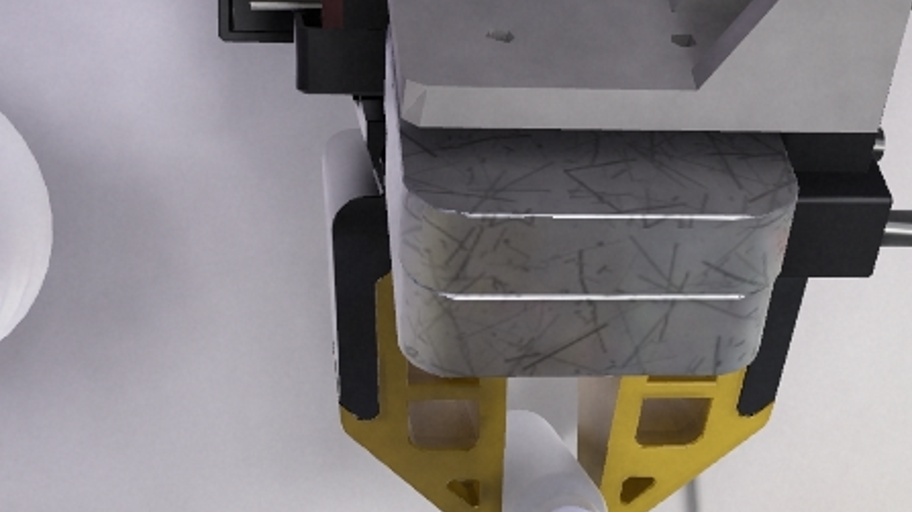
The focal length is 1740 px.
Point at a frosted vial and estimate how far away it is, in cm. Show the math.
Location: (545, 455)
Edge pixels: (502, 500), (574, 459)
Apparent size = sqrt((574 - 502)**2 + (500 - 459)**2) = 83 px
Real size ~ 1.4 cm
Distance from the camera = focal length * real size / apparent size = 1740 * 1.4 / 83 = 29.3 cm
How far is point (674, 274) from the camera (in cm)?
18.2
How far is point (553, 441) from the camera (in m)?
0.294
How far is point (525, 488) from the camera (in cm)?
26.9
